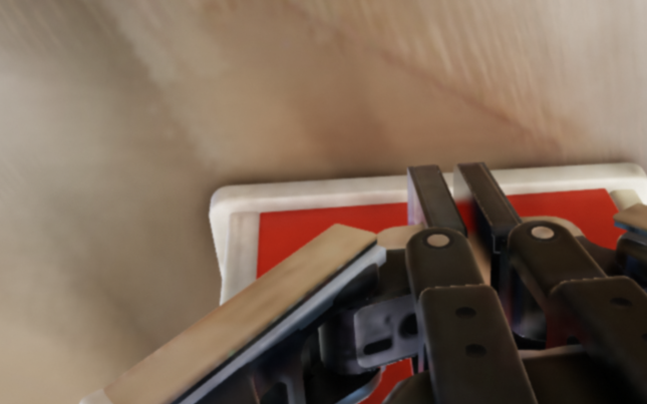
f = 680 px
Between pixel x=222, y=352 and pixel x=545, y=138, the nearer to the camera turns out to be pixel x=222, y=352.
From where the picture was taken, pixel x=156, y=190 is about 229 mm away.
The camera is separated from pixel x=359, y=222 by 217 mm.
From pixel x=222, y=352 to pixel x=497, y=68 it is 141 mm.
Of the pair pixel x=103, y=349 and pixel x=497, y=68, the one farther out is pixel x=103, y=349.
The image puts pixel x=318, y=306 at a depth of 111 mm.
